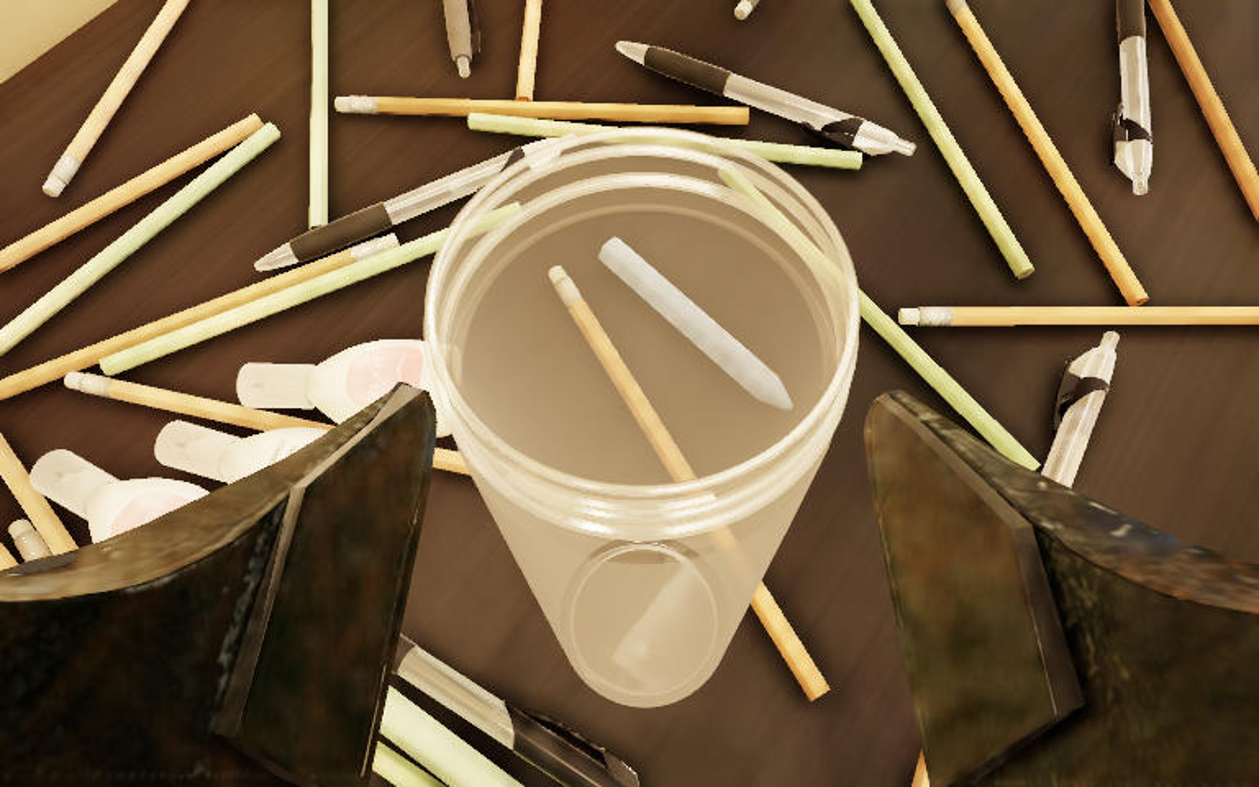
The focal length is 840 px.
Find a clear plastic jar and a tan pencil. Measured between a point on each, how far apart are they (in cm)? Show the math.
Clear plastic jar: at (681, 368), depth ≈ 17.7 cm
Tan pencil: at (725, 118), depth ≈ 37.3 cm
Gap in the image plane ≈ 12.1 cm
Depth gap = 37.3 - 17.7 = 19.6 cm
Total distance = √(gap in the image plane² + depth gap²) = √(12.1² + 19.6²) = 23.0 cm
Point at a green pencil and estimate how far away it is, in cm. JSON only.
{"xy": [190, 194], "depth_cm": 35.8}
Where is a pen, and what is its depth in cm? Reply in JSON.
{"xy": [482, 707], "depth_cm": 26.0}
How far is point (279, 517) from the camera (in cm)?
9.8
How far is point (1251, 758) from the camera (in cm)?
6.1
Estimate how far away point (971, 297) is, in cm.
33.6
